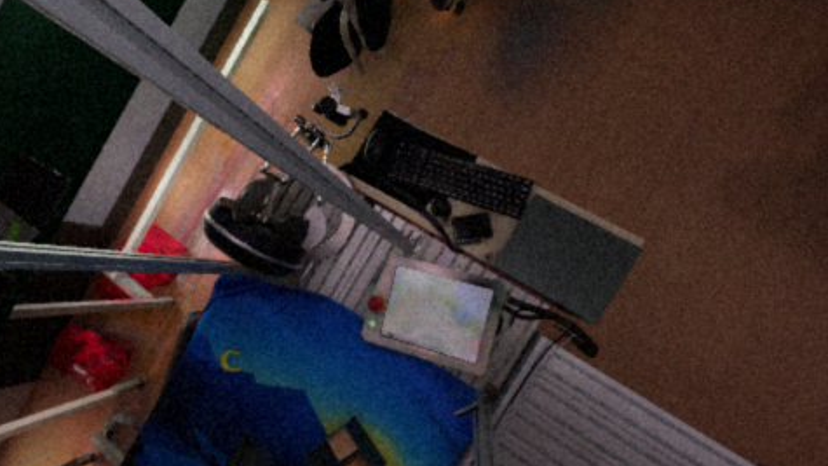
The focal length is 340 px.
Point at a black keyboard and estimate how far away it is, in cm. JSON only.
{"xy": [419, 159], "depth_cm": 90.8}
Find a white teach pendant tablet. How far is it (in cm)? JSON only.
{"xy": [433, 306], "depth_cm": 85.1}
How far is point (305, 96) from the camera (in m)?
1.843
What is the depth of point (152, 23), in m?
0.172
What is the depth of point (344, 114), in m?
0.804
